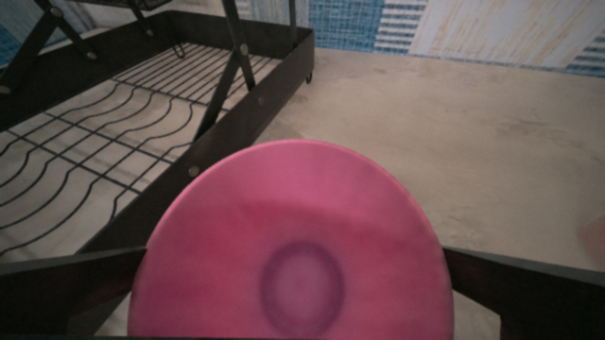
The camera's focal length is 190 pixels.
Would the black dish rack at [102, 61] be more than 0.5 m from the camera in this shot?
Answer: no
Along the viewing direction, how far away is the point at [141, 120], in meters?
Answer: 0.267 m
Say the depth of the point at [88, 281]. In meters, please.
Answer: 0.037 m
I wonder if the point at [307, 185] is further away from the camera than the point at [237, 113].
Answer: no
The point at [271, 308] and the point at [421, 127]: which one is nearer to the camera?
Answer: the point at [271, 308]
